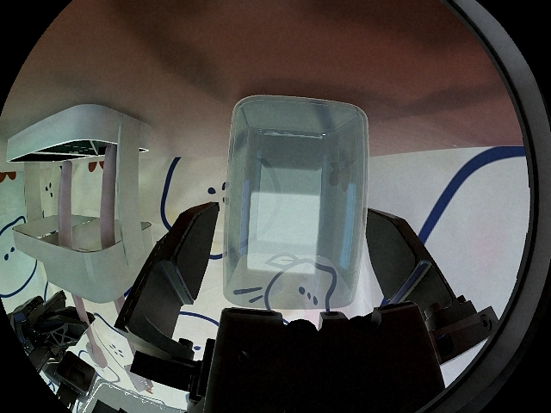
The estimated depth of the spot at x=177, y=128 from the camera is 14.2 centimeters.
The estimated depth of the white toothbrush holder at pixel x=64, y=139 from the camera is 5.8 centimeters.
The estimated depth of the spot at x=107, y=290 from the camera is 8.0 centimeters.
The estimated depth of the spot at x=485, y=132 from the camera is 6.1 centimeters.
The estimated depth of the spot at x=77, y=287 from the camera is 7.2 centimeters.
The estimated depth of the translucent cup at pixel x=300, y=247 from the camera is 8.4 centimeters.
